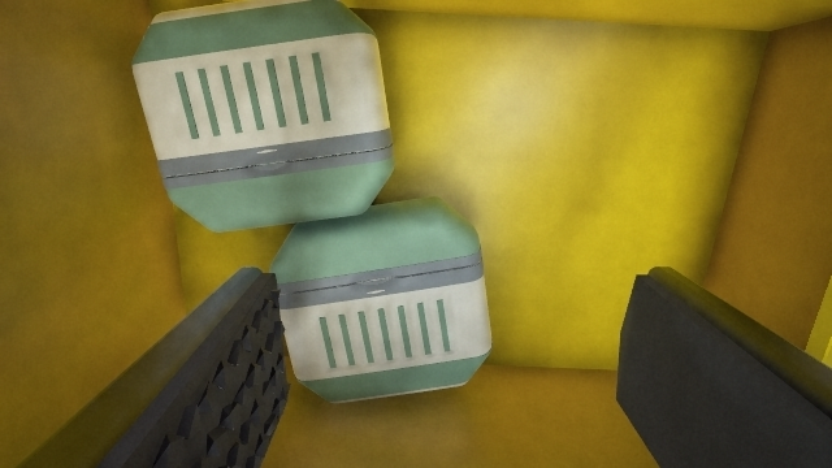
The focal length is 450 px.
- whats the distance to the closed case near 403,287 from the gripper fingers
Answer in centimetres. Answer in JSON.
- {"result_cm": 2.1}
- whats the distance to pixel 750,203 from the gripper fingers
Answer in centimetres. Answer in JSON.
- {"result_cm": 7.9}
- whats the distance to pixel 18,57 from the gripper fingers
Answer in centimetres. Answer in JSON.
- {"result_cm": 8.1}
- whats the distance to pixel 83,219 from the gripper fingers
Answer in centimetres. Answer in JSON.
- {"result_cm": 7.1}
